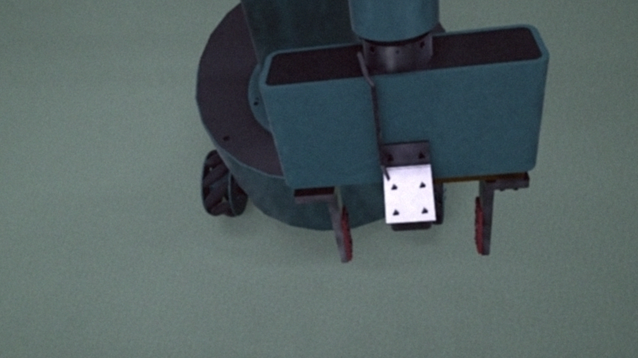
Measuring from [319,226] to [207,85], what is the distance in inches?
13.51

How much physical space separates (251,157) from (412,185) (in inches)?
27.89

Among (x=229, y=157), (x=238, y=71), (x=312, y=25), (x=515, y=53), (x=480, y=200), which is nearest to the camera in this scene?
(x=515, y=53)

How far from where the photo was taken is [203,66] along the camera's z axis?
113.9 cm

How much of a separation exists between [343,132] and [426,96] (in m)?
0.051

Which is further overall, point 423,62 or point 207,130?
point 207,130

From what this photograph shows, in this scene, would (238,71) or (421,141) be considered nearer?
(421,141)

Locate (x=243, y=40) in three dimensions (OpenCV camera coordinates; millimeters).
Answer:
(-147, -271, 1157)

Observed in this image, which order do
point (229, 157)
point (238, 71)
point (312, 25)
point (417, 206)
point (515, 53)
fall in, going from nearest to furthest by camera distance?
1. point (515, 53)
2. point (417, 206)
3. point (312, 25)
4. point (229, 157)
5. point (238, 71)

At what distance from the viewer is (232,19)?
46.77 inches

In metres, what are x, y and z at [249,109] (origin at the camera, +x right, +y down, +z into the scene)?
(-0.126, -0.126, 1.076)

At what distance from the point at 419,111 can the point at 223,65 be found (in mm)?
860

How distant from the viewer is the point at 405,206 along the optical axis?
336 millimetres

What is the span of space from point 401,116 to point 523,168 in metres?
0.081

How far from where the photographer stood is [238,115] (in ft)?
3.521

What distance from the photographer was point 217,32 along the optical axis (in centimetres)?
117.6

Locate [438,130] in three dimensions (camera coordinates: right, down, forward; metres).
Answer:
(0.067, -0.027, 0.333)

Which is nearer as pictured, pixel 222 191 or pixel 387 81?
pixel 387 81

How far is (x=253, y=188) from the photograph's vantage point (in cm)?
110.3

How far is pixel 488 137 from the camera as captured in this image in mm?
334

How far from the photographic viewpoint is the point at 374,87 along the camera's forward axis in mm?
312

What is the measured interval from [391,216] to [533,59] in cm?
11.2

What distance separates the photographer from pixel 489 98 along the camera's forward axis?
317mm
